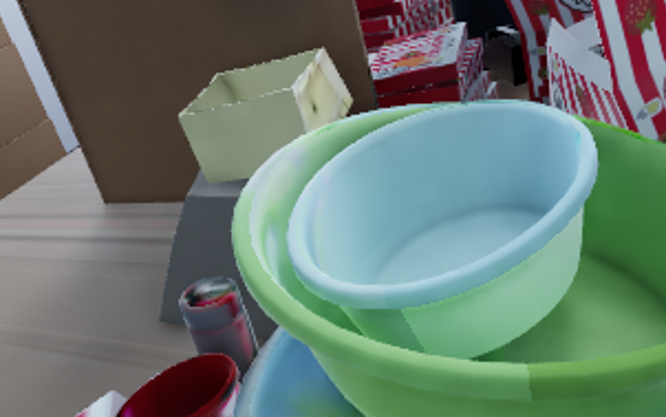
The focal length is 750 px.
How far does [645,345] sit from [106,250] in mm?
918

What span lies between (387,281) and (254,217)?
104mm

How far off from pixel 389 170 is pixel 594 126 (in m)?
0.136

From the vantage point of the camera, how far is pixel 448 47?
113.1 centimetres

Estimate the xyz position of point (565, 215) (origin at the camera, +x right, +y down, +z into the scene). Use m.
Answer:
(0.117, 0.004, 0.406)

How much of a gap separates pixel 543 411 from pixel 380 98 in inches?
31.68

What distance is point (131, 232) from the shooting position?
1239 mm

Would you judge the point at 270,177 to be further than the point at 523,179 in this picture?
No

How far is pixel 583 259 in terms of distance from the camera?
0.544 m

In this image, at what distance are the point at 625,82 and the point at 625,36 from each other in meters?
0.039

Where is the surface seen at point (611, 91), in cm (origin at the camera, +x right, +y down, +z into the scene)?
(22.8, -9.6, 66.5)

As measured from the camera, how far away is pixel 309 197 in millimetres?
452

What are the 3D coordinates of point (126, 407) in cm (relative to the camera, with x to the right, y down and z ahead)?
(-18.3, 17.7, 64.3)

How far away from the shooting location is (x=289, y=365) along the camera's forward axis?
1.573ft

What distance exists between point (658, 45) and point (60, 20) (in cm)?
90.7

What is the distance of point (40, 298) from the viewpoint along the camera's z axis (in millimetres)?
1105

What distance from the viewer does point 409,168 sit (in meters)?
0.517

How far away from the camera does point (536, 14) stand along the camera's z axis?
1117 millimetres

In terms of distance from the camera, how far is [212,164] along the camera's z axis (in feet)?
3.028
